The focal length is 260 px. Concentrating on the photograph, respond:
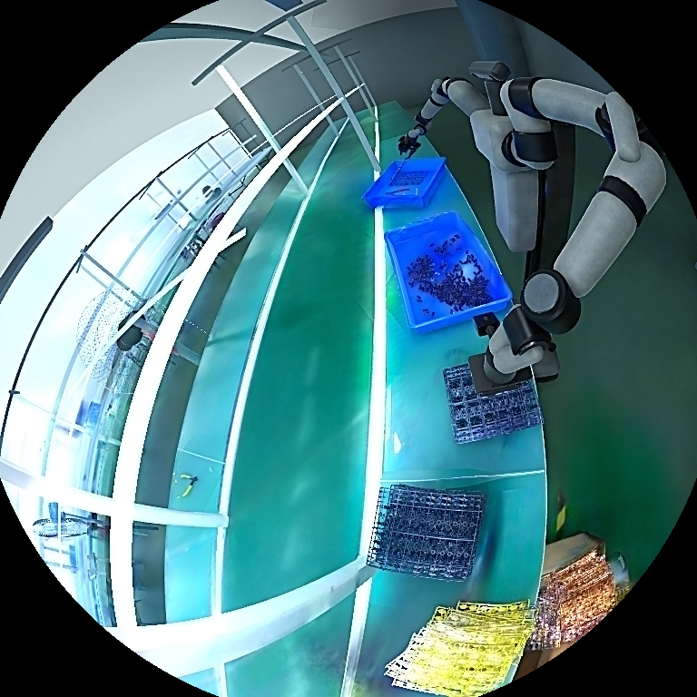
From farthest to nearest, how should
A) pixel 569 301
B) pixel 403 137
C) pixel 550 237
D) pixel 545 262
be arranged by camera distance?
pixel 403 137
pixel 545 262
pixel 550 237
pixel 569 301

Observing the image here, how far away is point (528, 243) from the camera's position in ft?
1.91

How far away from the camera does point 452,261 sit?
75.6 centimetres

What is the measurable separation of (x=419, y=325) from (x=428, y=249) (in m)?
0.37

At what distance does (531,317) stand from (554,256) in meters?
0.69

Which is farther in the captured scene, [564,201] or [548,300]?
[564,201]

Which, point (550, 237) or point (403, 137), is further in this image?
point (403, 137)

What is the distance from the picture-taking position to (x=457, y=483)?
46.4 centimetres

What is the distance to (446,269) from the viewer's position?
0.75 metres

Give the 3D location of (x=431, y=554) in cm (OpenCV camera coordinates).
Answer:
(15.4, 38.2, 35.1)

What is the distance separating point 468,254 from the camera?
74.1 centimetres

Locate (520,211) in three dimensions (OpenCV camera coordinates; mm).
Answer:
(455, -364, 502)

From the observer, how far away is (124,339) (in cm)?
100.7

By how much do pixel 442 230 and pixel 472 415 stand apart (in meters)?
0.70

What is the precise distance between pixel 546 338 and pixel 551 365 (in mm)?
1023

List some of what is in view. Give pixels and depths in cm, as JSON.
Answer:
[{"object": "dark plastic parts runner", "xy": [458, 554], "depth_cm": 31.9}, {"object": "blue plastic tray", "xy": [406, 242], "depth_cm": 89.3}]

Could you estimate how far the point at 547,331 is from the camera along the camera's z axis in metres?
0.25

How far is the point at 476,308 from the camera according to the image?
581 millimetres
